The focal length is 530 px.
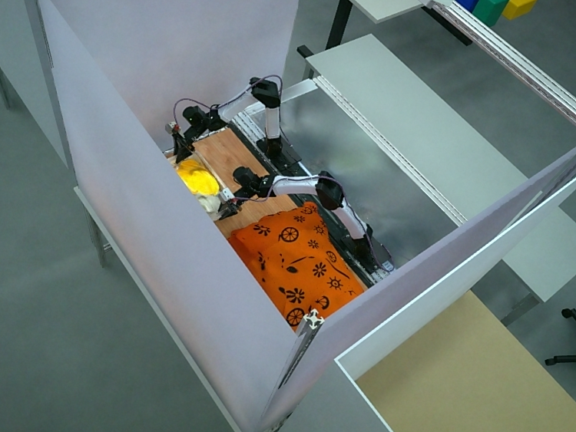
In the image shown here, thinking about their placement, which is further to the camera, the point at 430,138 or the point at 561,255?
the point at 430,138

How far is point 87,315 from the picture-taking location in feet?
8.669

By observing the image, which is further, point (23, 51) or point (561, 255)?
point (561, 255)

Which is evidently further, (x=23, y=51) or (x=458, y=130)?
(x=458, y=130)

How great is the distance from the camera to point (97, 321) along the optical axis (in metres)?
2.637

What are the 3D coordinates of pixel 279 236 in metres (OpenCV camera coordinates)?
(-0.033, 0.078, 1.988)

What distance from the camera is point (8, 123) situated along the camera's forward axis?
3198 millimetres

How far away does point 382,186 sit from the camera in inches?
96.27

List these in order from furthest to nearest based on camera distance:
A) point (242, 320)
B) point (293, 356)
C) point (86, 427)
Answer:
1. point (86, 427)
2. point (242, 320)
3. point (293, 356)

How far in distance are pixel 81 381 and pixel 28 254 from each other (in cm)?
75.7

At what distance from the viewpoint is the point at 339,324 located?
3.817ft

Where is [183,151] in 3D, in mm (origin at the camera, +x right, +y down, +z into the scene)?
(-435, -267, 2189)

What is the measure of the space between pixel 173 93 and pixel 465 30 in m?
1.157

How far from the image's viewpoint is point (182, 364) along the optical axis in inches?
102.19

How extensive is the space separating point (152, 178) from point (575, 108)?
118.2cm

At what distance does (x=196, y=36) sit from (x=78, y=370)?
162.5 centimetres

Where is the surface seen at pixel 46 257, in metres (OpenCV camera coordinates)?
(-1.267, 0.218, 2.772)

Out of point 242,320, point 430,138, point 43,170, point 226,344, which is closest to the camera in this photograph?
point 242,320

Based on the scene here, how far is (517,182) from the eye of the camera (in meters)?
2.666

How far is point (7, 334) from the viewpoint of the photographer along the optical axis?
2524 mm

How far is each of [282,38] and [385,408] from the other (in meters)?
1.596

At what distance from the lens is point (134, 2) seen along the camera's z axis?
171.7 centimetres

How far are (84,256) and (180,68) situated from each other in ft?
4.150
